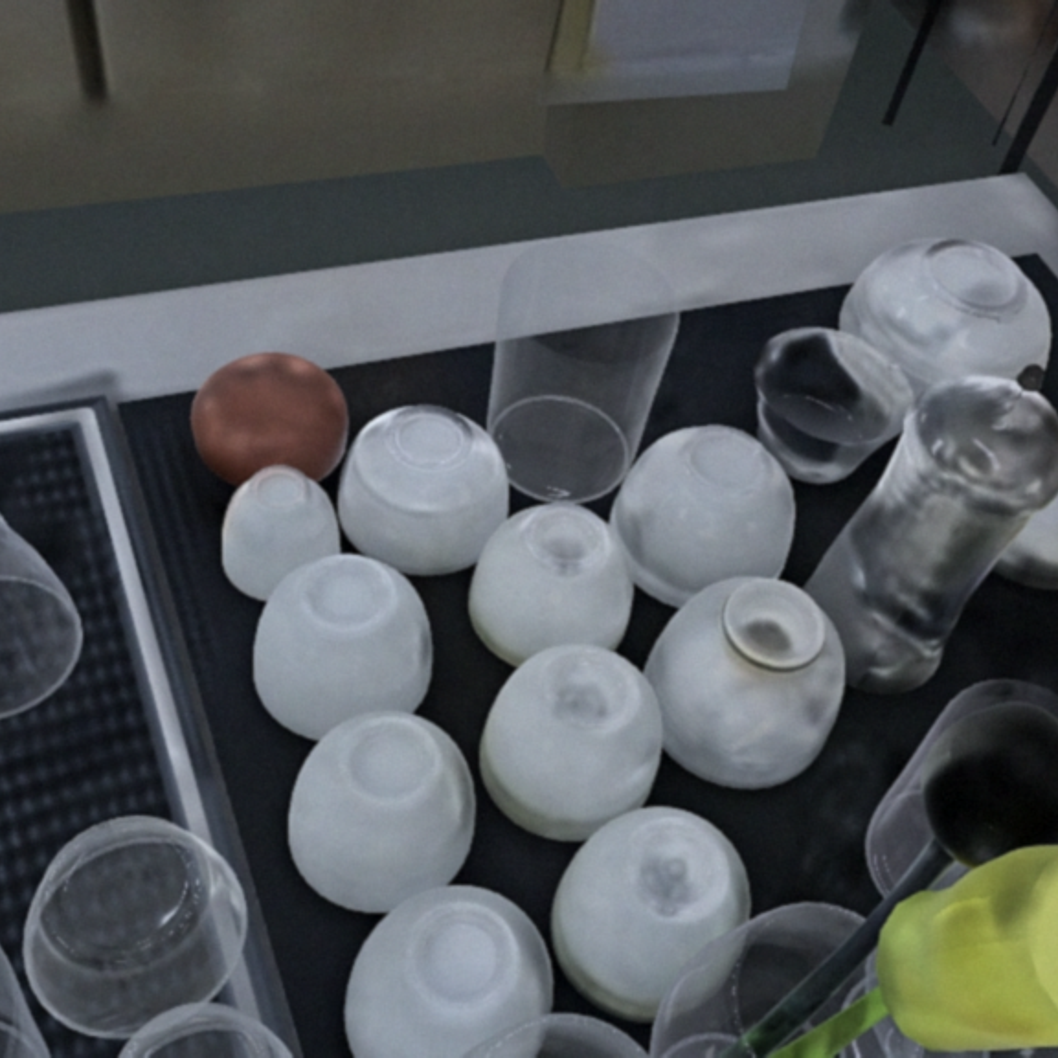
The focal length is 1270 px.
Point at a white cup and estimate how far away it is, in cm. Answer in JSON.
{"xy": [570, 715], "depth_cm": 50.3}
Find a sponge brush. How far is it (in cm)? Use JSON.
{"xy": [959, 959], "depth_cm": 31.7}
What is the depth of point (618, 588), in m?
0.572
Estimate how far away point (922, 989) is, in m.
0.343
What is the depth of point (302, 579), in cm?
51.7
